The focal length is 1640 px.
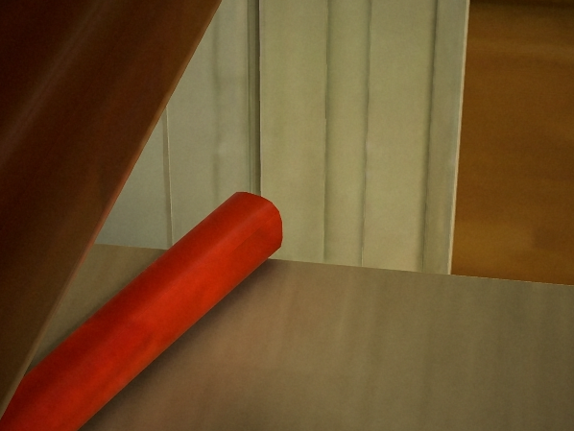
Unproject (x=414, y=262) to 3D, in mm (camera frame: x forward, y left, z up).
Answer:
(1809, -140, -52)

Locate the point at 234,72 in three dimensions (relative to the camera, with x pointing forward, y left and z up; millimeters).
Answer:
(1708, 54, 149)

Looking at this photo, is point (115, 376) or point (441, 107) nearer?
point (115, 376)

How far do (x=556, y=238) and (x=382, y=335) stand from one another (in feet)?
5.504

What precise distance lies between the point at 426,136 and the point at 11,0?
148.4cm

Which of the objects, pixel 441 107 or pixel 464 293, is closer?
pixel 464 293

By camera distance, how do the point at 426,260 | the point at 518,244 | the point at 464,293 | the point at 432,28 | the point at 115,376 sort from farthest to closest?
the point at 518,244, the point at 426,260, the point at 432,28, the point at 464,293, the point at 115,376

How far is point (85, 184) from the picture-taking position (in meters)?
0.237

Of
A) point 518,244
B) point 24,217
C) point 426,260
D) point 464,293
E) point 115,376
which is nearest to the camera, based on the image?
point 24,217

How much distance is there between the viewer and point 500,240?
2056 mm

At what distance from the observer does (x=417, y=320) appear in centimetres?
41.7

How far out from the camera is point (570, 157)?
2.225 metres

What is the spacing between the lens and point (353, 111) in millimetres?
1723

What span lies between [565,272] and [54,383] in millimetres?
1676

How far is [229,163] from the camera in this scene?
1769 millimetres

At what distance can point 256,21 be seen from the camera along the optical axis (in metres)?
1.693

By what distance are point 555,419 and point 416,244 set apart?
55.65 inches

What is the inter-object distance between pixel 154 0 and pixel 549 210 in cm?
188.1

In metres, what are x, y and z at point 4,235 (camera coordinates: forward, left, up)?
(0.207, 0.036, -0.003)

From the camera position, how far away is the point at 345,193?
1.779m

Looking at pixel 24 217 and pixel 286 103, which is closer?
pixel 24 217

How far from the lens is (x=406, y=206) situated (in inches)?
69.75

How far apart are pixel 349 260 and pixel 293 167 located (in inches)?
5.26
